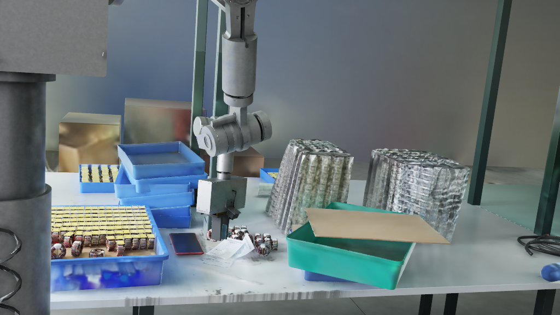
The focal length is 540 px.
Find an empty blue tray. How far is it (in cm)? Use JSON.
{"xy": [140, 159], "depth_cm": 184.0}
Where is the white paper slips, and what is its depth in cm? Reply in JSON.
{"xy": [238, 247], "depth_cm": 149.6}
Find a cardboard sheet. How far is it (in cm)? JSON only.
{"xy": [345, 223], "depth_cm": 145.0}
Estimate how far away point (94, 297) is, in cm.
116.9
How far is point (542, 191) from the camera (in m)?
1.941
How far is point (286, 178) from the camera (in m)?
1.822
